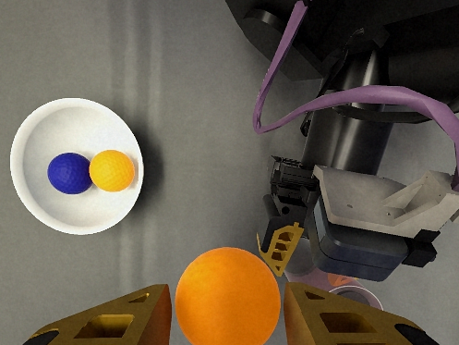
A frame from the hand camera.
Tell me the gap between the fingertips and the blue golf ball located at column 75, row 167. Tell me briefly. Distance is 21.0 cm.
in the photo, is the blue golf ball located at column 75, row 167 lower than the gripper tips No.
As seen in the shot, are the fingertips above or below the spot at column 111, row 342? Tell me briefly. In the shot, the fingertips are above the spot at column 111, row 342.
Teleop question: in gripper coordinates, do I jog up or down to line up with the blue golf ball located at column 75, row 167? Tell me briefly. It's down.
